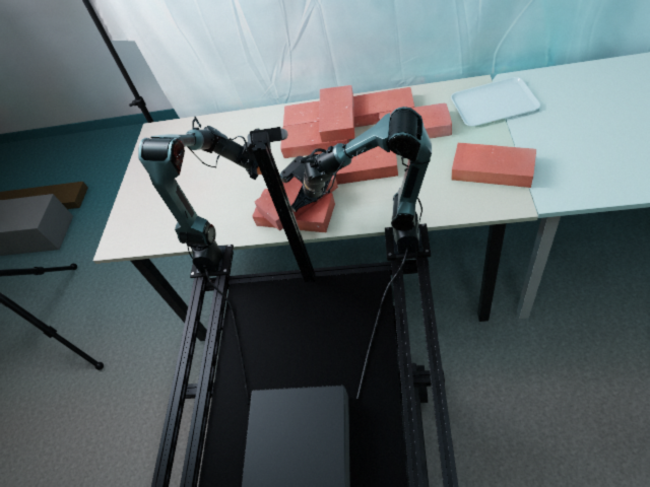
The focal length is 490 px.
[request] So how far away from us is the light blue tray seen at <495, 100> in this picture in m? Answer in JSON.
[reply] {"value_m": 1.74}
[request] Say the depth of the red brick seen at <334, 98>. In m, please. Answer in JSON.
[reply] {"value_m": 1.75}
[request] which is nearer, the grey box seen at <26, 230> or the spot at <11, 301>
Answer in JSON.
[reply] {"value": "spot at <11, 301>"}
[request] Tell me by how much the spot at <634, 70> is farther from the camera than the spot at <331, 468>. In m, please. Answer in JSON.
[reply] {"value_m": 0.65}
[request] For this image, is the camera closer to the spot at <560, 140> or not, when compared with the spot at <351, 364>? Answer in JSON.
[reply] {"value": false}
[request] Report the depth difference of the spot at <434, 271> with respect to the spot at <525, 456>. In m, please. Answer in JSON.
[reply] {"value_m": 0.52}
[request] How much distance lies between the spot at <525, 456> and the light blue tray seen at <495, 100>, point to point in m? Answer in JSON.
[reply] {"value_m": 1.26}
[request] Could you work out the distance between the red brick seen at <334, 98> and the grey box seen at <26, 230> in m? Answer in JSON.
[reply] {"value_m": 1.91}
